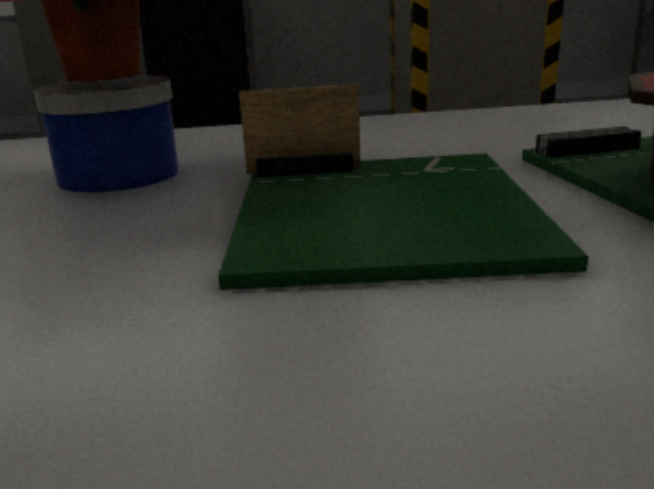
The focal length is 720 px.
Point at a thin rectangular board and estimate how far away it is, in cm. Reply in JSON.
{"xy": [286, 132], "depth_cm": 44.6}
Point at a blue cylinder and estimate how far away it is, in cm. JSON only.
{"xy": [137, 120], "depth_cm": 45.8}
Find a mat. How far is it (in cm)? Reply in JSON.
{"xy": [602, 159], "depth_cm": 43.5}
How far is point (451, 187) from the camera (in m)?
0.40
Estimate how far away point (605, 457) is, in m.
0.19
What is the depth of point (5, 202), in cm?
46.1
